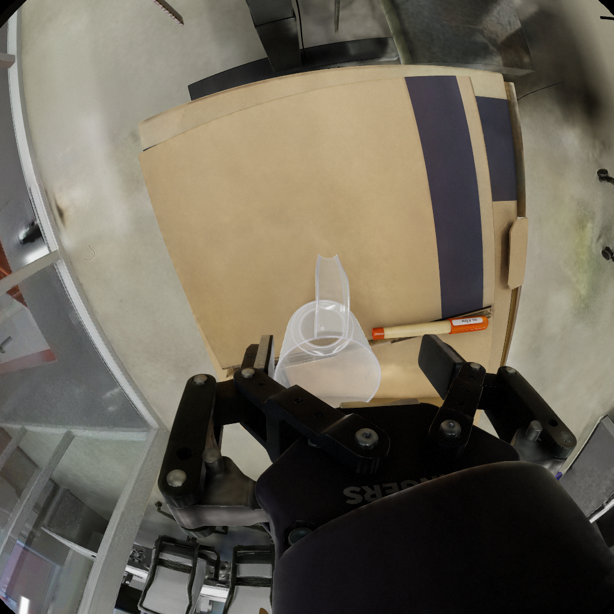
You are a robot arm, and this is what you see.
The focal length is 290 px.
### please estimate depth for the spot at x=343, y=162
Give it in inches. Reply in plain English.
Close to 8.7 inches.

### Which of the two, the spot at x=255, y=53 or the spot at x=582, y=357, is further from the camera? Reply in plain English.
The spot at x=582, y=357 sits farther back.

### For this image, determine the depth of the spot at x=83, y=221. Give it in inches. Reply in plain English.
I'd say 36.0 inches.

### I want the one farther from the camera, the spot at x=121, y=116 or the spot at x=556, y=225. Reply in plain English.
The spot at x=556, y=225 sits farther back.

